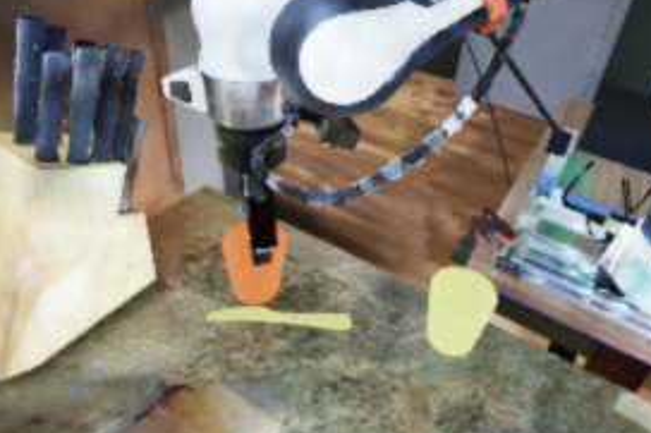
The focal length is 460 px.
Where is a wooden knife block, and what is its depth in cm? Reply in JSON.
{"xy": [17, 240], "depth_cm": 42.8}
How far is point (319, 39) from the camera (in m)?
0.307
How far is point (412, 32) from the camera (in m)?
0.320
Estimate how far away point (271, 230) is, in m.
0.464
